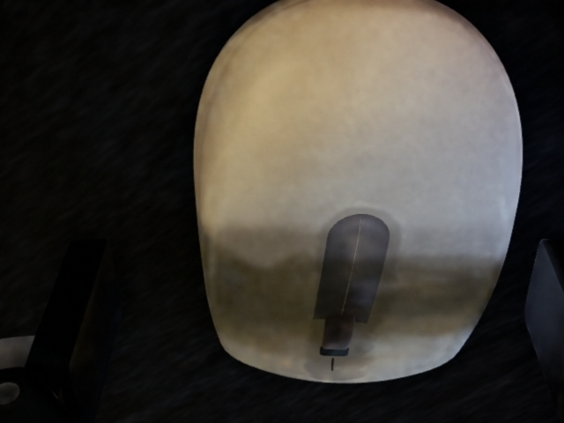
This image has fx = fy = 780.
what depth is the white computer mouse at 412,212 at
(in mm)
133 mm
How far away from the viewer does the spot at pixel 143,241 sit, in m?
0.179 m
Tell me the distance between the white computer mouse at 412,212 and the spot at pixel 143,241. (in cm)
7.1 cm
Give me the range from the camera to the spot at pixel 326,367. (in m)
0.169 m
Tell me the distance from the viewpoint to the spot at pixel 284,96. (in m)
0.128 m
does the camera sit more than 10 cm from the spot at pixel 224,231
yes
